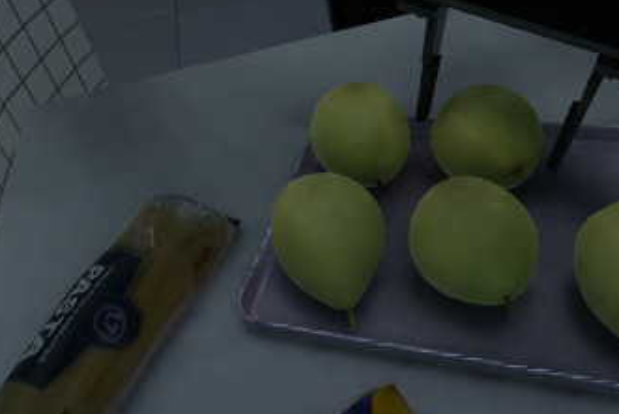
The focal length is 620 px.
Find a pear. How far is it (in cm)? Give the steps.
Position in the image: (335, 212)
Edges: (306, 291), (345, 177)
Size in pixels = √((345 - 306)² + (291 - 177)²) = 120 px
True size ≈ 7.6 cm
Depth = focal length × true size / size in pixels = 620 × 7.6 / 120 = 39.3 cm
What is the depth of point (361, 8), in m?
0.977
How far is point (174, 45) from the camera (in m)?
2.227
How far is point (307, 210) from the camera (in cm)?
38.0
